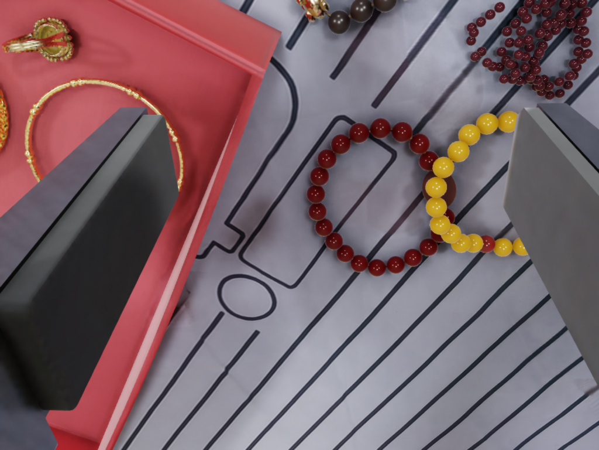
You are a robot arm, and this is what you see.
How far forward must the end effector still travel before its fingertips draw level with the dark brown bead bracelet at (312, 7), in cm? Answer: 10.3 cm
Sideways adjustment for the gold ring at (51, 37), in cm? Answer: 8.9 cm to the left
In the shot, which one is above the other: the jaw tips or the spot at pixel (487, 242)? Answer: the jaw tips
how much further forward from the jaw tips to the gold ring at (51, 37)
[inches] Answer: 3.6 in
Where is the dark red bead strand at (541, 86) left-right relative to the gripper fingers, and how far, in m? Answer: 0.071 m to the right
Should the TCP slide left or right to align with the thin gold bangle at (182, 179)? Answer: left
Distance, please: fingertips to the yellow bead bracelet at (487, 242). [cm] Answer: 14.7 cm
